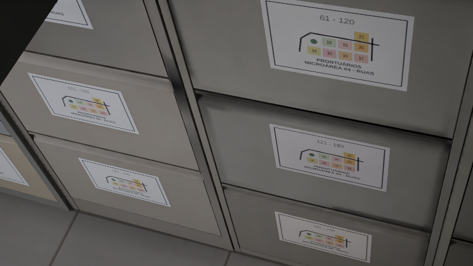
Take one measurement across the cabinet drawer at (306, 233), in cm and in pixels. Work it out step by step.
Real size: about 43.5 cm
Endpoints: (231, 215), (423, 261)
Size in the image = sqrt((423 - 231)^2 + (261 - 215)^2) = 197 px
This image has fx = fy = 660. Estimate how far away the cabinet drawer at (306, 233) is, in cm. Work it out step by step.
Distance = focal length * real size / size in the image = 660 * 43.5 / 197 = 145.7 cm
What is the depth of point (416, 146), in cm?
107.8
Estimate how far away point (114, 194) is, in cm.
166.3
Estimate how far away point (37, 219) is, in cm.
183.3
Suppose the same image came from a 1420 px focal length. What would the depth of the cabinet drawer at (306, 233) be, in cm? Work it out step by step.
Distance = focal length * real size / size in the image = 1420 * 43.5 / 197 = 313.6 cm
